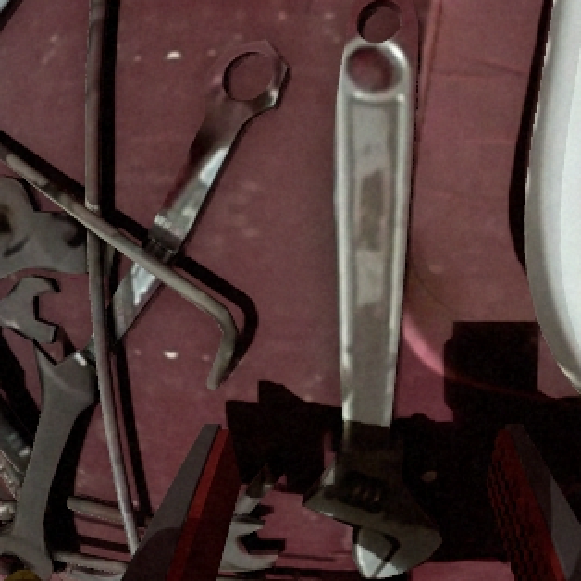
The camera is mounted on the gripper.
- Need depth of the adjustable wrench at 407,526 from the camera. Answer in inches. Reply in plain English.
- Depth: 6.3 in.
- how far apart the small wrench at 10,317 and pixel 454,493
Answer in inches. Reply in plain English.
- About 7.2 in apart.
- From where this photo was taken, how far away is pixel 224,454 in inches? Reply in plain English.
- Pixel 224,454 sits about 4.7 in away.
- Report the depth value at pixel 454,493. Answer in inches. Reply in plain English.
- Approximately 6.4 in.
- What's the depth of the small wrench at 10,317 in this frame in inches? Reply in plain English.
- 6.5 in or so.
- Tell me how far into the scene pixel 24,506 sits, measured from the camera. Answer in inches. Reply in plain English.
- I'd say 6.4 in.
